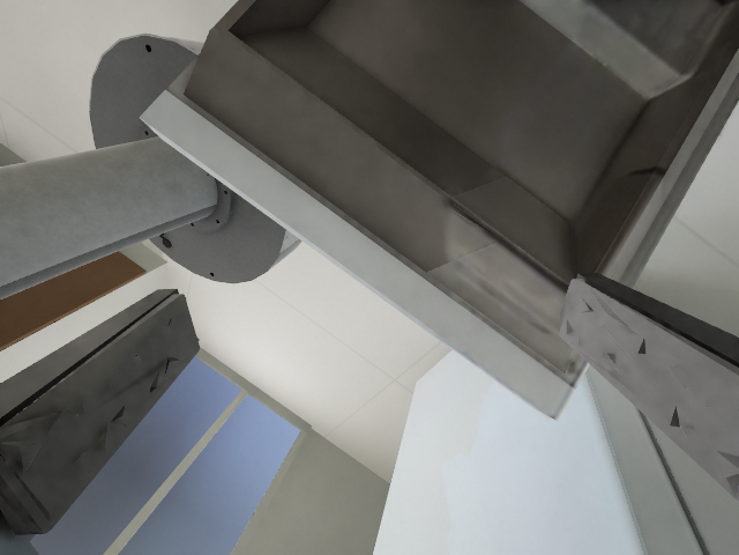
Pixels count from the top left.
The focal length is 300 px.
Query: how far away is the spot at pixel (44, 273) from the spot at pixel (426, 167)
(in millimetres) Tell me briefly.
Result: approx 556 mm
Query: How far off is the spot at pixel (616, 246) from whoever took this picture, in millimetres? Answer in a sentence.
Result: I'd estimate 249 mm.
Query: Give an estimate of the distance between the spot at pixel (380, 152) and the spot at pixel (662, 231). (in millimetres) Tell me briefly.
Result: Roughly 301 mm.
